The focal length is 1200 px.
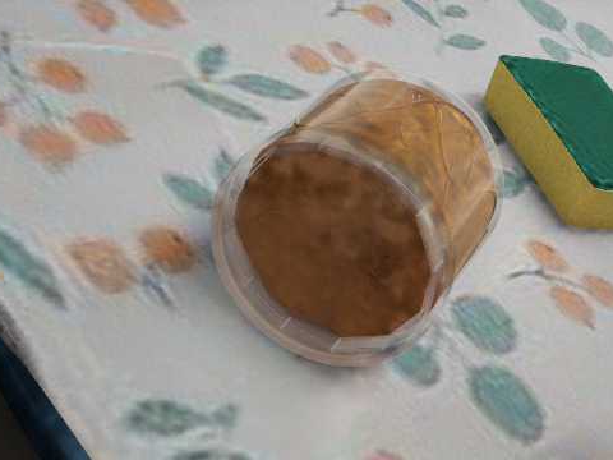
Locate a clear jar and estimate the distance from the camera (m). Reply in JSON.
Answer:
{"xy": [468, 174], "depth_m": 0.401}

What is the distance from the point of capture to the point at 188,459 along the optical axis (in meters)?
0.366

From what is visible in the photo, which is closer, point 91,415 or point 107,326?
point 91,415

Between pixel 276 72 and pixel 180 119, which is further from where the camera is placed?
pixel 276 72

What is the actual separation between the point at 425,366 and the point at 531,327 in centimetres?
6.4

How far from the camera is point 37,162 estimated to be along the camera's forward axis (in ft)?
1.433

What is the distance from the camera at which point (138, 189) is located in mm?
450

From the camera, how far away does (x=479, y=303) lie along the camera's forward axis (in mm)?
482

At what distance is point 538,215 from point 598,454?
0.139 meters

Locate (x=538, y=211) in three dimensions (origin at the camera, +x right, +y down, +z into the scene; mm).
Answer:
(108, -9, 553)

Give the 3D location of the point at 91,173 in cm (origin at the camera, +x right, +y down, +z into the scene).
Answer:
(-8.0, -2.1, 44.5)

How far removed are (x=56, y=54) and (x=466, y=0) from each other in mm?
282

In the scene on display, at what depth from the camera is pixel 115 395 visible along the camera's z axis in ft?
1.221

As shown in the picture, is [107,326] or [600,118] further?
[600,118]

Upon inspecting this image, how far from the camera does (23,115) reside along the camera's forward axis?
17.81 inches

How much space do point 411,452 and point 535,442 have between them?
0.185ft

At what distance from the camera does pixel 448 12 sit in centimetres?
66.5

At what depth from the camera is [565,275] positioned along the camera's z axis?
0.523 metres
